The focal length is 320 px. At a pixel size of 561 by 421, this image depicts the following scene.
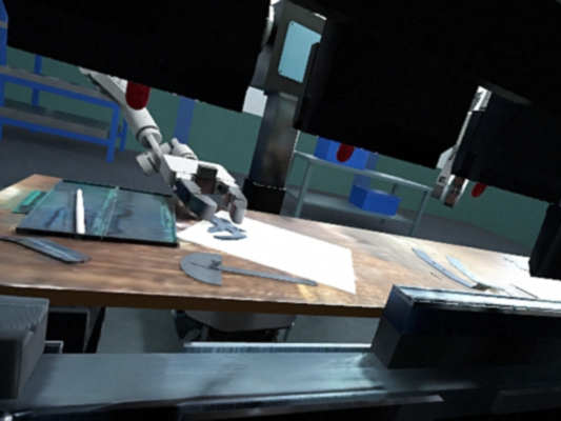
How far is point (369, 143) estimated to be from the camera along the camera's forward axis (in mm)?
298

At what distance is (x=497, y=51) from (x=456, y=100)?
49 millimetres

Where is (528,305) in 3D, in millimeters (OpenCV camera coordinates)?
(372, 143, 470)

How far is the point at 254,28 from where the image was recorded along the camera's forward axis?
0.743 ft

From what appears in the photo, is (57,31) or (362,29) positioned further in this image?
(362,29)

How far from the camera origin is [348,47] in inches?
9.87

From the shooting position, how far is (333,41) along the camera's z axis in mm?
255

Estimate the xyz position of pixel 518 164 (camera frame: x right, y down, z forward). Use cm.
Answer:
(26.1, -5.0, 34.4)

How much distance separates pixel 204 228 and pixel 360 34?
420 mm

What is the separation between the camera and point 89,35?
0.208m

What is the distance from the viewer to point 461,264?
808mm

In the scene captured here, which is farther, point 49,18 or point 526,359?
point 526,359

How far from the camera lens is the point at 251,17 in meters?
0.224

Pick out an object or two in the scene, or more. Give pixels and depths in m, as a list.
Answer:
- blue bent metal strip [477,286]: 0.640 m
- dark teal tray [116,206]: 0.562 m
- protractor [205,263]: 0.441 m
- white paper sheet [324,257]: 0.597 m
- white stick [79,197]: 0.536 m

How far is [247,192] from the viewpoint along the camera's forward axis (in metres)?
1.305

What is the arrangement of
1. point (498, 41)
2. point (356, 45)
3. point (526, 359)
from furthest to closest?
point (526, 359)
point (498, 41)
point (356, 45)

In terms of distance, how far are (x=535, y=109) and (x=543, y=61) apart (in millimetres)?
51

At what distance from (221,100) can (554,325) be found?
0.589 m
